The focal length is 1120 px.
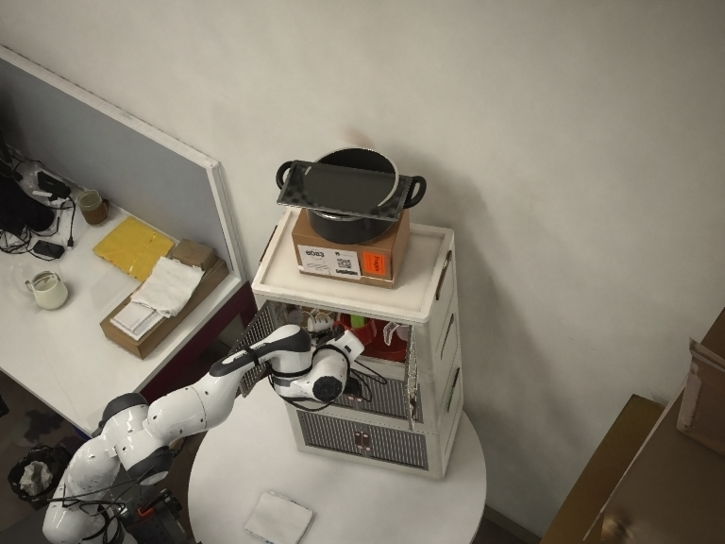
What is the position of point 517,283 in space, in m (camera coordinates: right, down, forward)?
(0.409, 0.031, 2.958)

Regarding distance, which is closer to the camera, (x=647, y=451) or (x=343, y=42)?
(x=647, y=451)

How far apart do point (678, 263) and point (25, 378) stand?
227.0cm

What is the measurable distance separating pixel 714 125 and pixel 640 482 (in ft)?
2.452

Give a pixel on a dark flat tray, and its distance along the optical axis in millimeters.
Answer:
(328,187), 2701 millimeters

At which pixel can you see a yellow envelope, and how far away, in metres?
[131,238], 4.108 metres

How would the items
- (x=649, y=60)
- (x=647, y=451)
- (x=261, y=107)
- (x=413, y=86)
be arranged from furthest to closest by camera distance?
(x=261, y=107)
(x=413, y=86)
(x=647, y=451)
(x=649, y=60)

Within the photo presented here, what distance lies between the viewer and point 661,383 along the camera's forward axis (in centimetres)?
285.2

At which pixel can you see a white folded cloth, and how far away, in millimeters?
(279, 515), 3342 millimeters

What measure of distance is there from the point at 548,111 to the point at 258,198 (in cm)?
135.1

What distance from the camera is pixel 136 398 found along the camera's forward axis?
257.6 centimetres

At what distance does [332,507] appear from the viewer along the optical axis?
336.6 cm

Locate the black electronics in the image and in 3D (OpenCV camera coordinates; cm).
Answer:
(13, 199), at (-133.4, -27.6, 429.5)

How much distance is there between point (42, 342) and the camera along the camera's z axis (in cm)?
387.0

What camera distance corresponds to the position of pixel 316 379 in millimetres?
2626

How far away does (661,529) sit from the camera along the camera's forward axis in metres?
2.265

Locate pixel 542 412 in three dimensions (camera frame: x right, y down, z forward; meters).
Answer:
(0.534, 0.416, 3.334)

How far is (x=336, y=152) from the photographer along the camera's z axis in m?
2.777

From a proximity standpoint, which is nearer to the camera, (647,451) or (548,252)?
(647,451)

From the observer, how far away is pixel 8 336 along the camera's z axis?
3.900 metres

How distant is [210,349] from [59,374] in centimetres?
102.2
